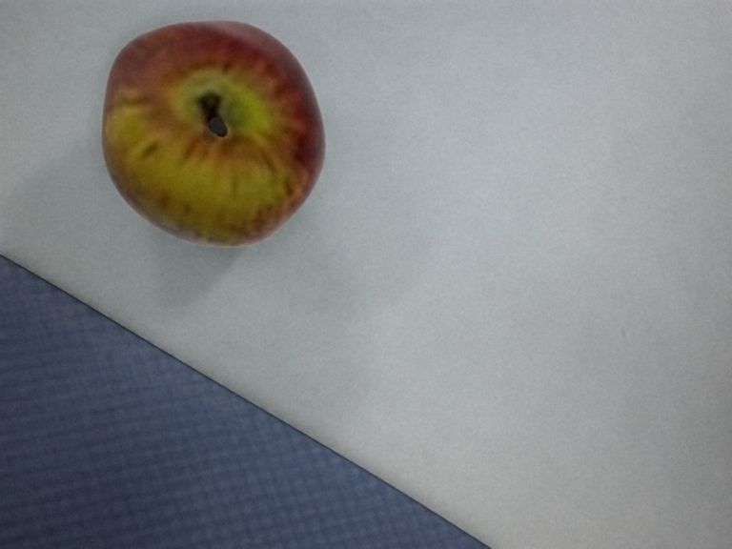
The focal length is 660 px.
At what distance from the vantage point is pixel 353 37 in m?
0.290

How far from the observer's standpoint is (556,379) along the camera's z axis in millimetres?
279

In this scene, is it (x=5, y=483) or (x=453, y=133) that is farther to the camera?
(x=453, y=133)

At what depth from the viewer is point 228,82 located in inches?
7.72

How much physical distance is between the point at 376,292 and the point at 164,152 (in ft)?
0.362

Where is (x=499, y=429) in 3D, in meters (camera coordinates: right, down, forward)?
(0.055, 0.064, 0.270)

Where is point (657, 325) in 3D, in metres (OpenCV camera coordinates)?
(0.129, 0.023, 0.292)

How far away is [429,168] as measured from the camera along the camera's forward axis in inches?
11.23

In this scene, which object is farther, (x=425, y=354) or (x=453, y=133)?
(x=453, y=133)

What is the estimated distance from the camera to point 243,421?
24.7 cm

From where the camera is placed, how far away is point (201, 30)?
0.650ft

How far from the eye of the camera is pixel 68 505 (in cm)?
23.0

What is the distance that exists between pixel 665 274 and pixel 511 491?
0.120 meters

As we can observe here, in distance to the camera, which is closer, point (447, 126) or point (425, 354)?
point (425, 354)

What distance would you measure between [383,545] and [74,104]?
0.210 meters

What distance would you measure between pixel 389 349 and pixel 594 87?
158mm

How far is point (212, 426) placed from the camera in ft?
0.800
